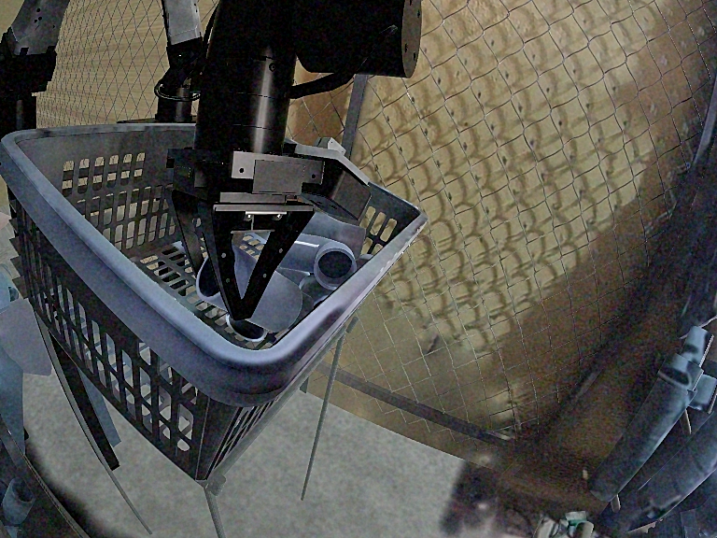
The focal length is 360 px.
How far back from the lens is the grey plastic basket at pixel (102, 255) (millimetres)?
Approx. 148 millimetres.
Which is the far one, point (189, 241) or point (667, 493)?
Point (667, 493).
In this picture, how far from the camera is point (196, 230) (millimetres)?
Approx. 512 millimetres.
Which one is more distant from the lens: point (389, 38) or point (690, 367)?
Point (690, 367).
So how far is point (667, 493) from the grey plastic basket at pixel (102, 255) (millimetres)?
Approx. 948 millimetres.
